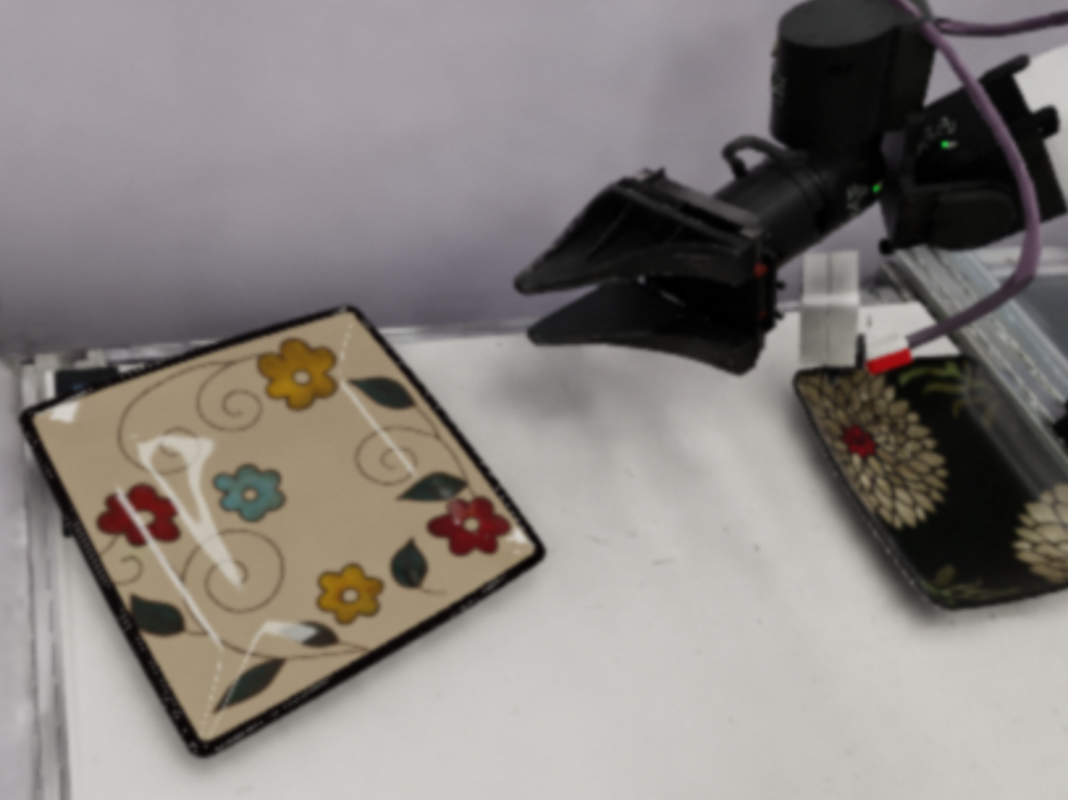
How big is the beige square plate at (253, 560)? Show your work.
True span ≈ 21.7 cm
Opposite edges: (101, 592), (440, 404)
Span in pixels = √((440 - 101)² + (592 - 404)²) = 388 px
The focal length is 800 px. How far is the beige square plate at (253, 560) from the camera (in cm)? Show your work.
Distance from the camera = focal length × true span / span in pixels = 800 × 21.7 / 388 = 44.7 cm
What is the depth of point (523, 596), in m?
0.457
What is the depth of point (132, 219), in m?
0.483
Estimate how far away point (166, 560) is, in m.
0.408
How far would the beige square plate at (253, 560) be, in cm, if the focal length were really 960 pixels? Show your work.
Distance from the camera = focal length × true span / span in pixels = 960 × 21.7 / 388 = 53.7 cm
